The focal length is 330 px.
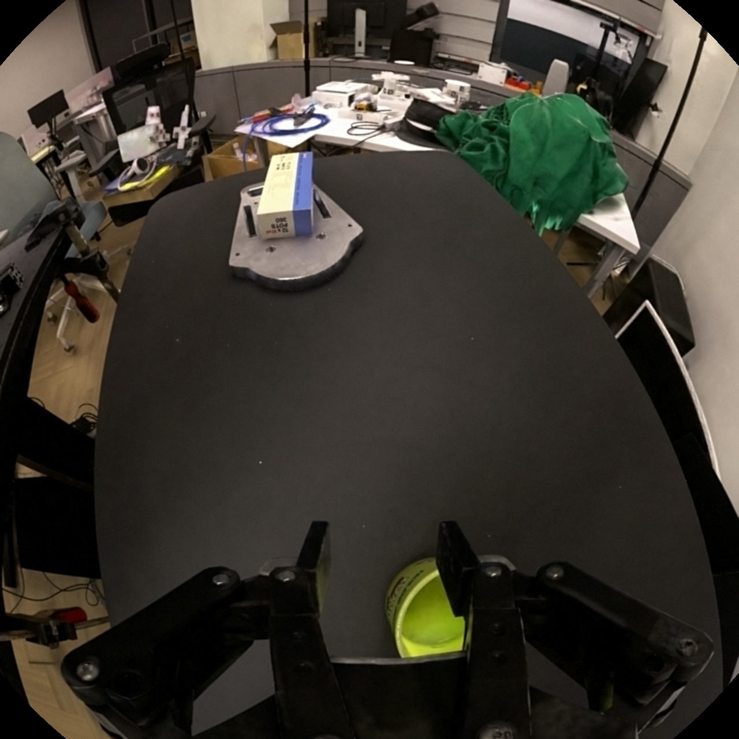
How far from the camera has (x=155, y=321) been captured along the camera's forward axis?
1.217 feet

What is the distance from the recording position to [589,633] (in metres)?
0.05

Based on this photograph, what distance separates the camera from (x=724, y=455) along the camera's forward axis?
55.1cm

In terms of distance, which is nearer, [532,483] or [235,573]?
[235,573]

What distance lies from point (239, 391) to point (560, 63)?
195.7 cm

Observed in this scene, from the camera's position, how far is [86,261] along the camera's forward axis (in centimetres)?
35.5

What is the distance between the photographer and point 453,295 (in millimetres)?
401

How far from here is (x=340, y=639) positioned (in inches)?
8.36

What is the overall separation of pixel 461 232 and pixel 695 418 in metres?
0.79

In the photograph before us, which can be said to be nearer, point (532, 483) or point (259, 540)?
point (259, 540)

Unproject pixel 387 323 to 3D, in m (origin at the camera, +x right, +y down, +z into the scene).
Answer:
(0.020, -0.053, 0.375)

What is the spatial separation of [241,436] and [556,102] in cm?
91.3

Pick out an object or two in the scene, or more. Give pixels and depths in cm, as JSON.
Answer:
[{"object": "green cloth", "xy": [558, 151], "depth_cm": 54.4}, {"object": "silver metal plate", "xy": [247, 253], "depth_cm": 40.4}]

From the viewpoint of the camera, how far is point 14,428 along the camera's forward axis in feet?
0.75

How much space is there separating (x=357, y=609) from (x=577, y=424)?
0.30m

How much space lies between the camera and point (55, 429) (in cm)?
31.0

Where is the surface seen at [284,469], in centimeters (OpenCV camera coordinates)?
(-7.9, 9.3, 28.8)

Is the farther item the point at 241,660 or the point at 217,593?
the point at 241,660
